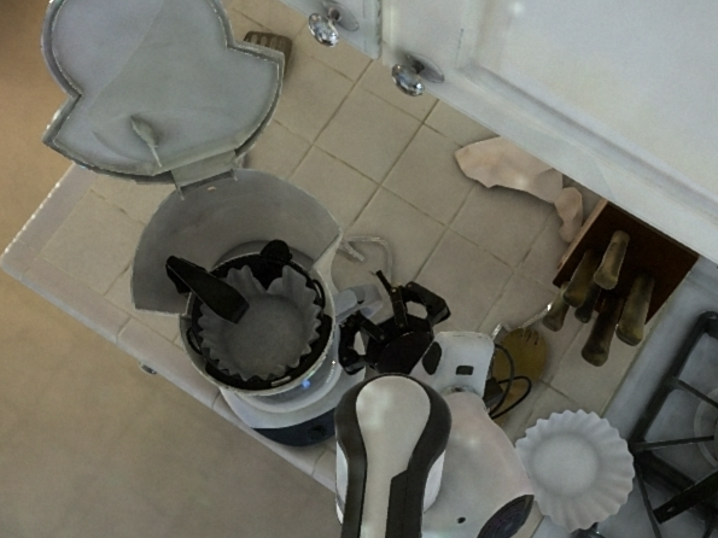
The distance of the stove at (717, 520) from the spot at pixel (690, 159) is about 25.9 inches.
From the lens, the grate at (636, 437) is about 40.6 inches away.
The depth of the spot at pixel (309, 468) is 40.5 inches.
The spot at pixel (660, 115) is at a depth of 19.0 inches.
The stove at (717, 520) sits 38.7 inches from the camera.
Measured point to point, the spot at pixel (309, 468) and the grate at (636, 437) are 16.8 inches apart.
